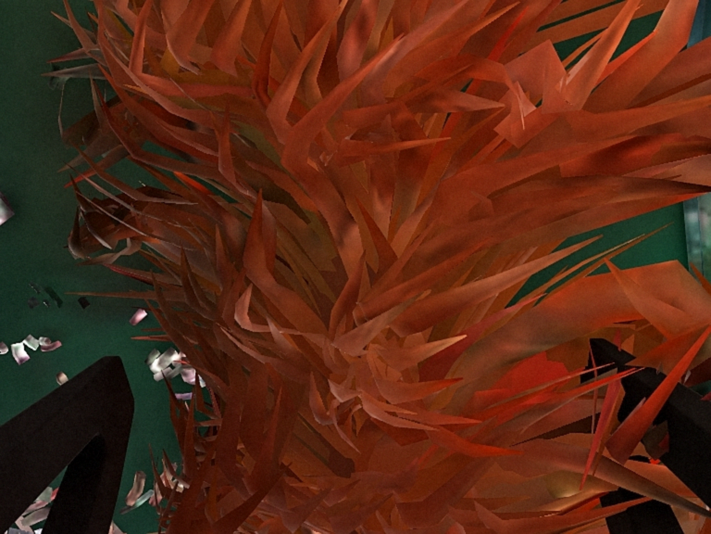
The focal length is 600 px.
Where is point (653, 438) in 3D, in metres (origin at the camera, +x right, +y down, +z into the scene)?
(0.042, 0.024, 0.085)

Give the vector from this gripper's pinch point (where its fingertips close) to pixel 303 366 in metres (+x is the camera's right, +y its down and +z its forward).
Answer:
(-0.009, -0.002, -0.007)

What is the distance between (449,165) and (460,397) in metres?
0.047

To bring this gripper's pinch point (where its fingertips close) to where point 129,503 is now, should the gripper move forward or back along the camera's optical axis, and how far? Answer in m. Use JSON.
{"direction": "forward", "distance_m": 0.053}

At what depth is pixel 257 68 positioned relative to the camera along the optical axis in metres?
0.097

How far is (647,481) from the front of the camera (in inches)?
3.64

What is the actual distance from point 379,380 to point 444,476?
0.105 ft

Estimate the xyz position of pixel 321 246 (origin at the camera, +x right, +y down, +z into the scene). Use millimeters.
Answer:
(-7, -4, 123)

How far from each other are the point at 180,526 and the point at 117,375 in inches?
1.19

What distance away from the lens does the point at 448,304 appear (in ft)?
0.293

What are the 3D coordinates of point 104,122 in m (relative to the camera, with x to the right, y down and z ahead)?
(-0.050, -0.029, 0.120)

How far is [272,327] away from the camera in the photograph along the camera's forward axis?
0.326ft

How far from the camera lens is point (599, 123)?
0.298 feet

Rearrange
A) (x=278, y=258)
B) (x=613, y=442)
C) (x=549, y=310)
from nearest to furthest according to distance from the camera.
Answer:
(x=613, y=442) → (x=549, y=310) → (x=278, y=258)

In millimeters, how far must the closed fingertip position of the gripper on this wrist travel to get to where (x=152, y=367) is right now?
76

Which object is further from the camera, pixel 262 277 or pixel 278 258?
pixel 278 258

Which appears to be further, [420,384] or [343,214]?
[343,214]

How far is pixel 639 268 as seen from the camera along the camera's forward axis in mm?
94

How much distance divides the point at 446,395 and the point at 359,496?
0.028 meters

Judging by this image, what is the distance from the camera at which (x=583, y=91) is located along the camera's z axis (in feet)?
0.292

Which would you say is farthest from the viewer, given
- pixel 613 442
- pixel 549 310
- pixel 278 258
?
pixel 278 258

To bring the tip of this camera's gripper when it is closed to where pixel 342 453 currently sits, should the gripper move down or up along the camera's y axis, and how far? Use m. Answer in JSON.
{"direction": "down", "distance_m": 0.021}

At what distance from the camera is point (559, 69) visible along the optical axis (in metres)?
0.092

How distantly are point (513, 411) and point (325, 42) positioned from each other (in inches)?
2.90

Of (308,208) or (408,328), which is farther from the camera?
(308,208)

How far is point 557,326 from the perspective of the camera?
105 mm

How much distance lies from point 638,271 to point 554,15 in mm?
63
